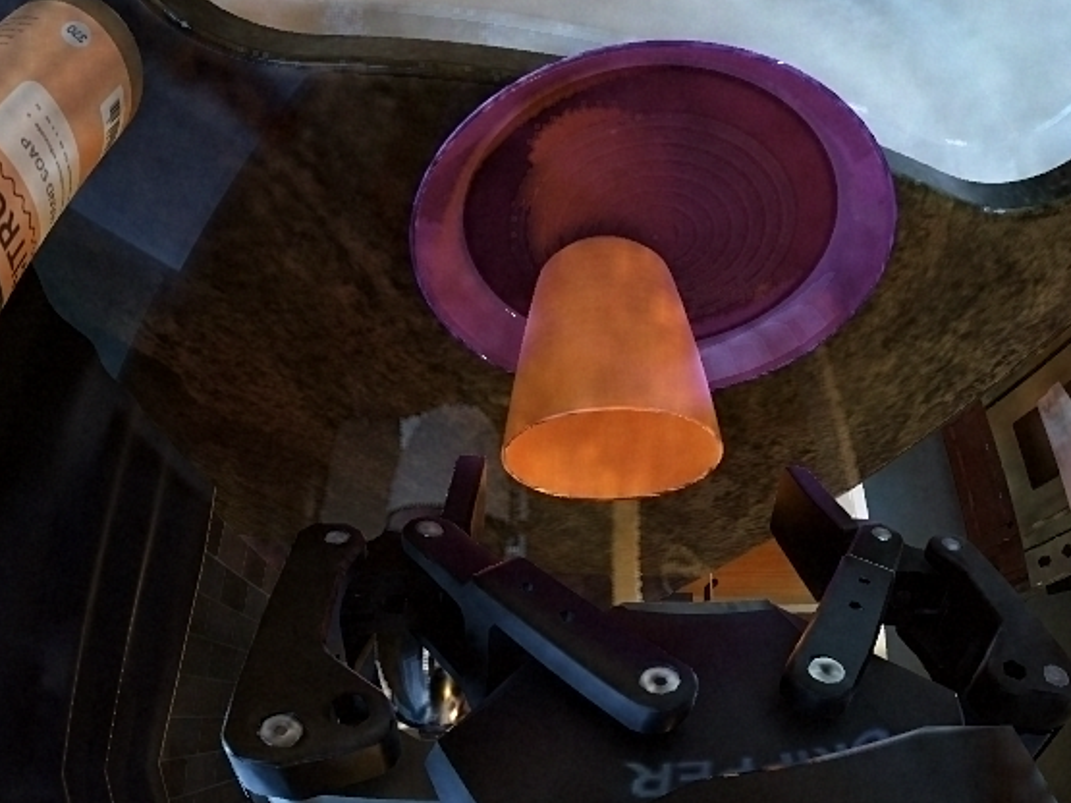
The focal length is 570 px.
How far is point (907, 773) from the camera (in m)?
0.031
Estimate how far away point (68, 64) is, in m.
0.108
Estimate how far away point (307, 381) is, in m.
0.327
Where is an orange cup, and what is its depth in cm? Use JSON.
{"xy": [620, 305], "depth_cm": 18.7}
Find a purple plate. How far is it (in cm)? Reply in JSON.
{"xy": [732, 151], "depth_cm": 17.9}
